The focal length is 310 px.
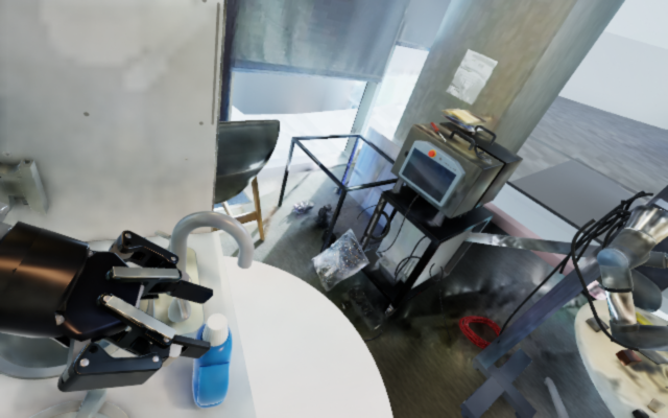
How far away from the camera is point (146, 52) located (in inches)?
14.01

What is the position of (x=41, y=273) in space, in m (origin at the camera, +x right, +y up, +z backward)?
(-0.199, -0.044, -0.211)

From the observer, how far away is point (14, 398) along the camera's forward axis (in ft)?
1.037

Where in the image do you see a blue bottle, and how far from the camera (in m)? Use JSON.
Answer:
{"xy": [205, 381], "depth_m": 0.301}

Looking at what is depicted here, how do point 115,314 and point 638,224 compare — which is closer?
point 115,314

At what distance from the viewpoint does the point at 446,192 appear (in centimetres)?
154.9

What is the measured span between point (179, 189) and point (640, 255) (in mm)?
1363

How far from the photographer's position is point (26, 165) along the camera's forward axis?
370mm

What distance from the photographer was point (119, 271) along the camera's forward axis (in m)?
0.265

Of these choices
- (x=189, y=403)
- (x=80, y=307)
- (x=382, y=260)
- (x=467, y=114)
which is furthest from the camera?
(x=382, y=260)

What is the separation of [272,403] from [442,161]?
124.8cm

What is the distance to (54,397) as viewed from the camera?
325mm

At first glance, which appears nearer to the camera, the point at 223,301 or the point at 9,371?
the point at 9,371

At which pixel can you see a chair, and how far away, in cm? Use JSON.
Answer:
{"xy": [241, 163], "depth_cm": 161.5}

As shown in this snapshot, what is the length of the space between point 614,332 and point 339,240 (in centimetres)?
137.8

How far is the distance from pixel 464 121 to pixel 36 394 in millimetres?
1878

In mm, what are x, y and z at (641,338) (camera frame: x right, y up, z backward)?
(986, -414, -996)

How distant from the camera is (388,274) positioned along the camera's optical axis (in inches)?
79.97

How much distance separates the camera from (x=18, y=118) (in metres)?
0.349
